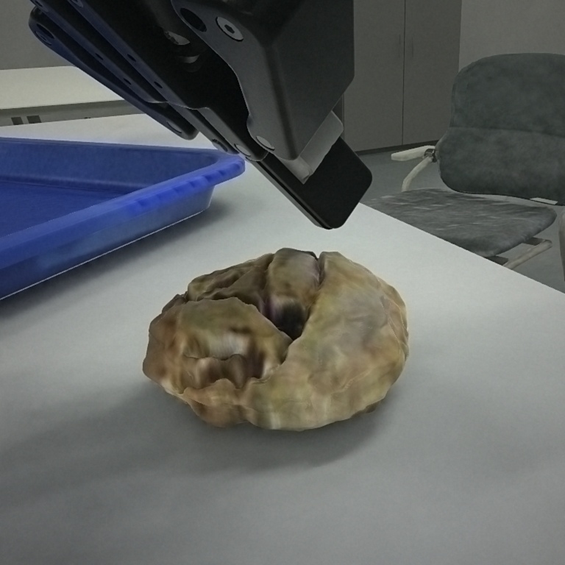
- estimated depth of the surface at 204,455: 198 mm
- dist the surface at 435,381 to the surface at 146,93: 130 mm
- the surface at 28,433 / the surface at 347,545 distance: 106 mm
- the surface at 204,455 distance from the surface at 215,188: 336 mm
- distant one of the surface at 215,188, the surface at 435,381: The surface at 215,188
- proximity winner the surface at 28,433 vs the surface at 146,93: The surface at 146,93
- distance to the surface at 452,169 minus distance to the surface at 347,545: 1942 mm
